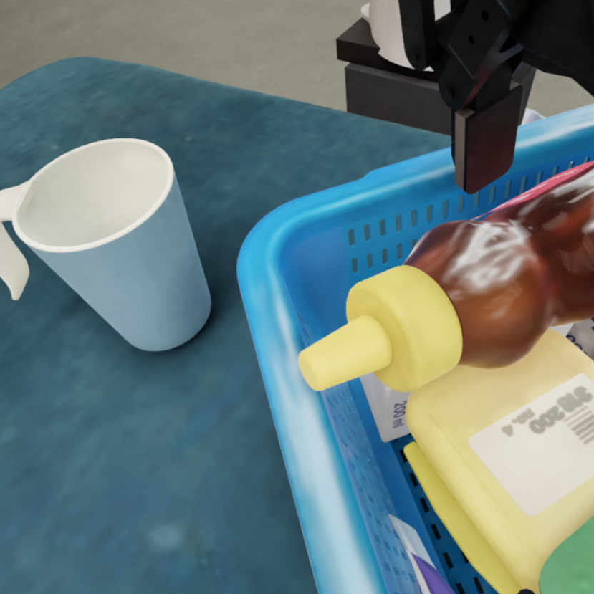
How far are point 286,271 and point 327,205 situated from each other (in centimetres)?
3.3

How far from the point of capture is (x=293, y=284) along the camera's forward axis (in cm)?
20.8

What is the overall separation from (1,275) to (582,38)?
28.4cm

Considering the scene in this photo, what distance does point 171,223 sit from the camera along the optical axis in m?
0.235

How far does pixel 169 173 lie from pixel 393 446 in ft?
0.571

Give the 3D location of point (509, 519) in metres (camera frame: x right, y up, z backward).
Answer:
(0.068, -0.071, -0.157)

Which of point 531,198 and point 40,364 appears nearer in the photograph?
point 531,198

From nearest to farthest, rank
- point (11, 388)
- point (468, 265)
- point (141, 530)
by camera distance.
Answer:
point (468, 265) < point (141, 530) < point (11, 388)

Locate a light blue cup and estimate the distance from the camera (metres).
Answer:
(112, 261), 0.221 metres

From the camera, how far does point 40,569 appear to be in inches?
9.18

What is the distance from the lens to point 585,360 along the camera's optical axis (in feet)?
0.607

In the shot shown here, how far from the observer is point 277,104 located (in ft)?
1.466

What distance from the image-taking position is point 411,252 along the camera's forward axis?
17.8cm

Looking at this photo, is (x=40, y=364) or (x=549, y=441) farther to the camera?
(x=40, y=364)

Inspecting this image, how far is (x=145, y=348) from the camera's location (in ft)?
0.971

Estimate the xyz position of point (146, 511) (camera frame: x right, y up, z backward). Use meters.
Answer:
(-0.076, -0.109, -0.243)

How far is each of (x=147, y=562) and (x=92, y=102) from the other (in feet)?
1.454

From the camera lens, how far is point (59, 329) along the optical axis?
0.321m
